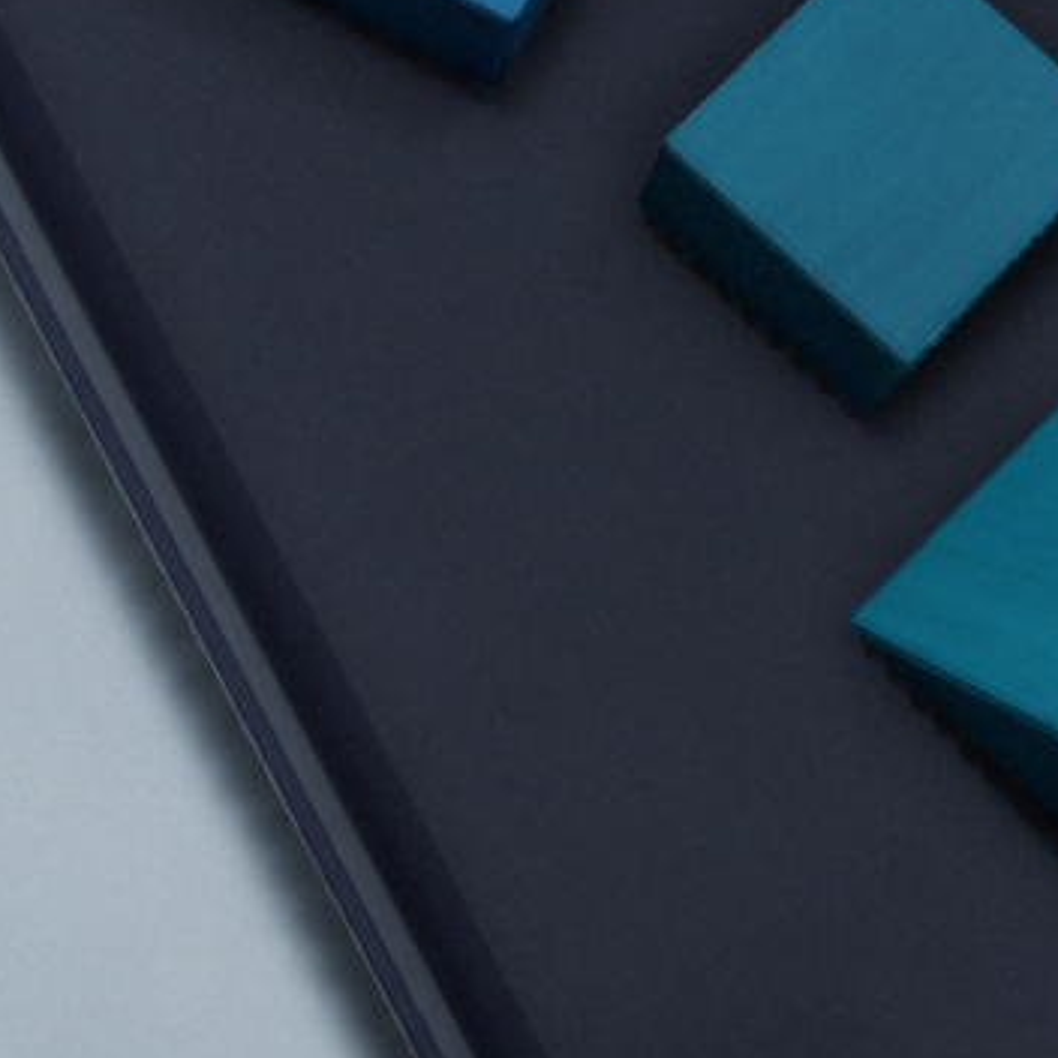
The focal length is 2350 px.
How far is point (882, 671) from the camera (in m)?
0.20
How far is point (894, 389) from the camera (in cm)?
20.5
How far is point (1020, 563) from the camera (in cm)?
19.4
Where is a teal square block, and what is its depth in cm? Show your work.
Pixel: (843, 118)
Endpoints: (743, 300), (1012, 26)
Size in the image = sqrt((1012 - 743)^2 + (300 - 26)^2) = 384 px
Physical size ≈ 3.1 cm
Distance = focal length * physical size / size in the image = 2350 * 3.1 / 384 = 19.0 cm
